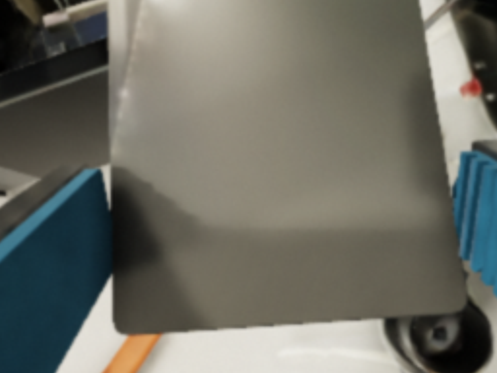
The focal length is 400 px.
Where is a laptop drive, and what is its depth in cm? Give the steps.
Position in the image: (249, 20)
Edge pixels: (108, 117), (434, 96)
Size in the image = √((434 − 108)² + (117 − 96)²) = 327 px
Actual size ≈ 7.0 cm
Distance = focal length × actual size ÷ size in the image = 400 × 7.0 ÷ 327 = 8.6 cm
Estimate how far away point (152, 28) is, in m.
0.091
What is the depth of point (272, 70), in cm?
8.8
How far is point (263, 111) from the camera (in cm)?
8.6
